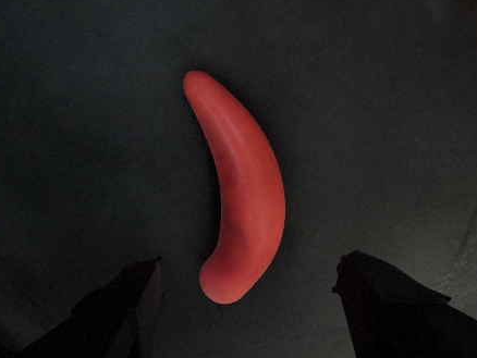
Taken left-right from the claw, the spot at 371,51 is located 3.7 cm right.
Relative to the end effector, the spot at 134,64 falls on the left.
The straight-line distance between the gripper tips and the red chile is 1.2 cm.
Measured along the approach axis, the fingertips are short of the spot at 371,51 by 3.0 cm.
Counting only the direction the gripper points, the spot at 134,64 is ahead of the jaw tips by 3.1 cm.
